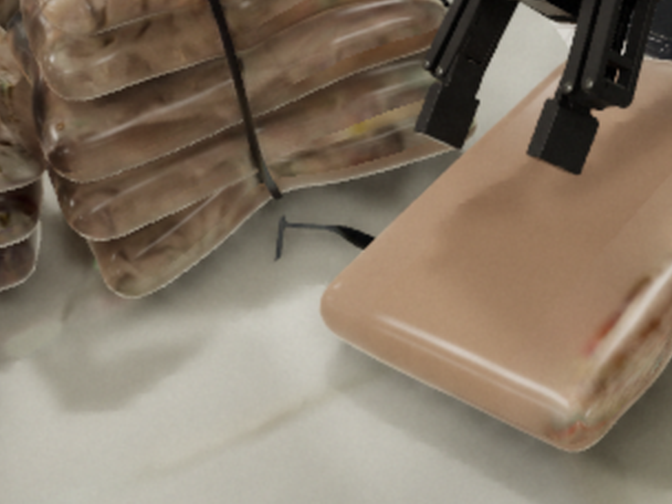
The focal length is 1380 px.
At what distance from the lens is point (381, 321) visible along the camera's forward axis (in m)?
0.507

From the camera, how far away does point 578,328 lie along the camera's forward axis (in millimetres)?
462

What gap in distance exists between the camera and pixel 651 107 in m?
0.532

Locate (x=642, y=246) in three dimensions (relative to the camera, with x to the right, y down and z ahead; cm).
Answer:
(10.5, -0.2, 47.8)

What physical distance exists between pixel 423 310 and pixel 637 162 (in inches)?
3.83

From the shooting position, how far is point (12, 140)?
1.981ft

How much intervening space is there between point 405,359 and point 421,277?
0.032 metres

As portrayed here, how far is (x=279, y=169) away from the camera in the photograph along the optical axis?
605 mm

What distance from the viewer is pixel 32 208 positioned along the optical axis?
620 millimetres

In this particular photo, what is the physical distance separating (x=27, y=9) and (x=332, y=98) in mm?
137

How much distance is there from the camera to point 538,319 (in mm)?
472

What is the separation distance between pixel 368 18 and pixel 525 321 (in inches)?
6.46

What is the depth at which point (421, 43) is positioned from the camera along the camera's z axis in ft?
1.900

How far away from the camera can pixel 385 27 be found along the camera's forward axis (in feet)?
1.878

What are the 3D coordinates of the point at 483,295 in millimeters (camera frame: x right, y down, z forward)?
(52, 15, 491)

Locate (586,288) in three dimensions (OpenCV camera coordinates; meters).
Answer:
(0.086, 0.012, 0.474)

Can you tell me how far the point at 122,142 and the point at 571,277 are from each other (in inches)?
7.80
